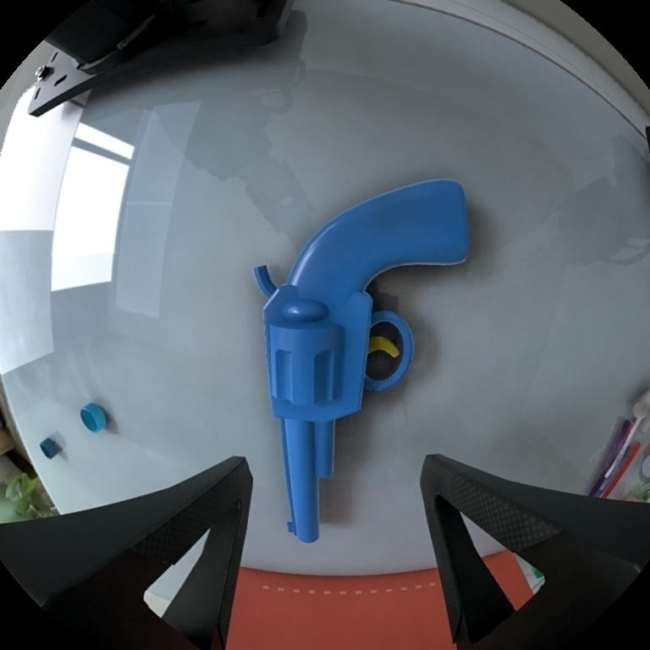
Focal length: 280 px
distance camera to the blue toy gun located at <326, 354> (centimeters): 10
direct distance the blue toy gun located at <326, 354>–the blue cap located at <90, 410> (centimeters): 17
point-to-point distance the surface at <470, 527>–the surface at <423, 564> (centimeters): 6
